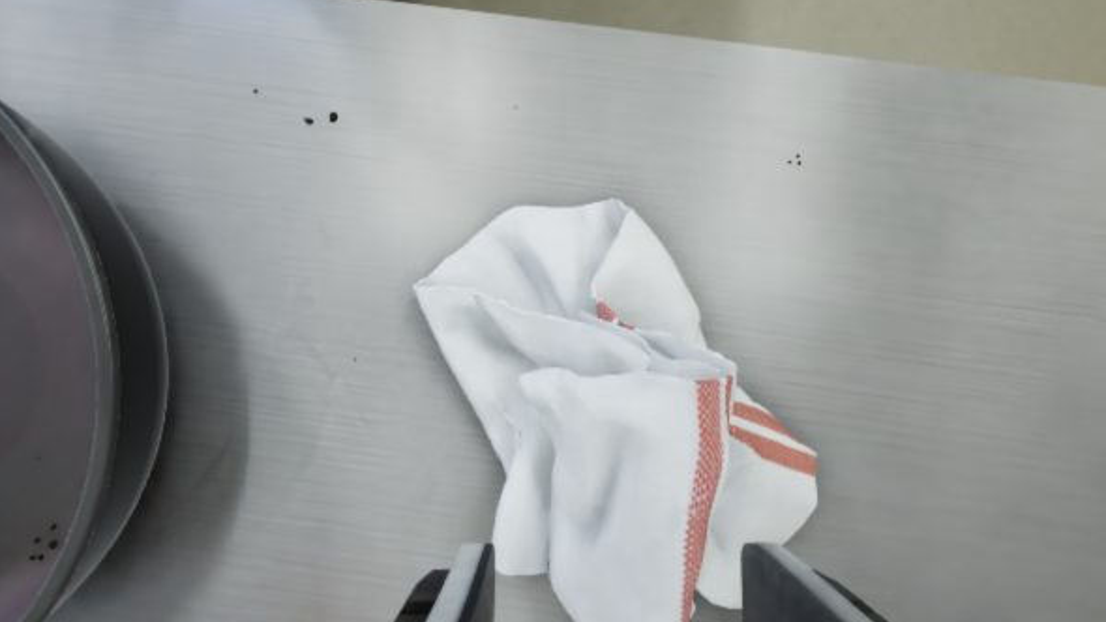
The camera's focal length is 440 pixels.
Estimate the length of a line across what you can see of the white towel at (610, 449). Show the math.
Actual span ≈ 20.5 cm
Edge pixels: (462, 247), (727, 608)
Apparent span = √((727 - 462)² + (608 - 247)²) = 448 px
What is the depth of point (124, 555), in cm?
23.1
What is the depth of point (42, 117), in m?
0.232
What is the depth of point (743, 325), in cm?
22.5
